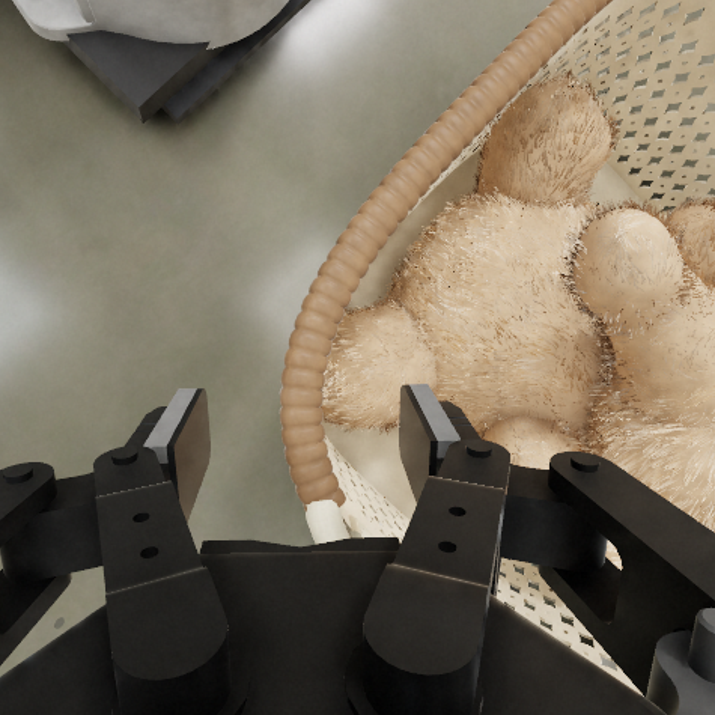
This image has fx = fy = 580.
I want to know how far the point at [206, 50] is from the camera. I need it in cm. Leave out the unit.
28.7
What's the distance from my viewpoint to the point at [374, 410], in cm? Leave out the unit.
26.8
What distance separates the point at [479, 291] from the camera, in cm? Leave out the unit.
26.3
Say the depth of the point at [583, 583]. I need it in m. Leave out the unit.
0.110
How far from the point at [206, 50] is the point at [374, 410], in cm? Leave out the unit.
20.1
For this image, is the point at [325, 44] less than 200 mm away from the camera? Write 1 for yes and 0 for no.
0
